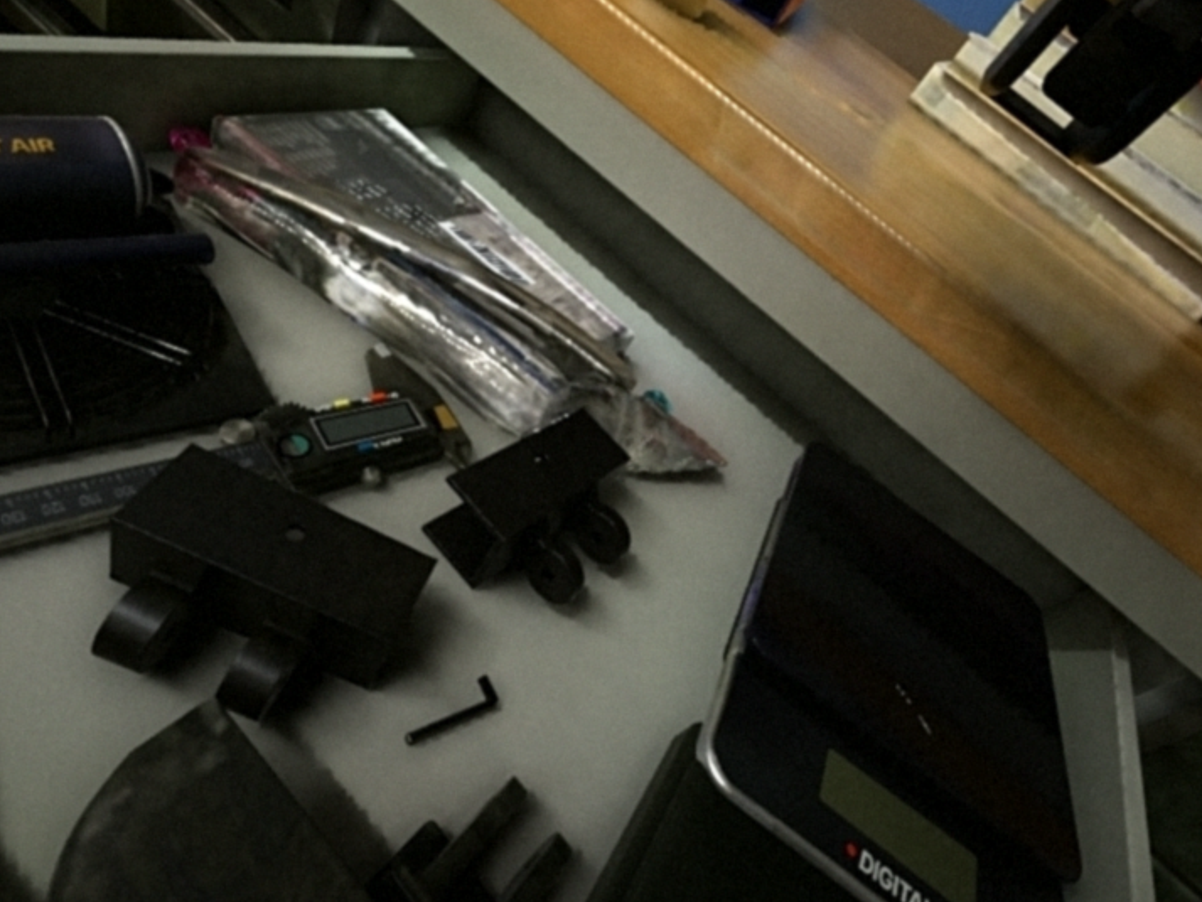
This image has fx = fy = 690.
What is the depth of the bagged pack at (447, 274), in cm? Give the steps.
Actual span: about 28.7 cm
Endpoints: (224, 116), (719, 466)
Span in pixels = sqrt((719 - 224)^2 + (466 - 116)^2) = 606 px
Distance = focal length * actual span / span in pixels = 690 * 28.7 / 606 = 32.7 cm
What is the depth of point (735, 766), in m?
0.220
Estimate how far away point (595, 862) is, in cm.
21.2
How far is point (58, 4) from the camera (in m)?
0.507
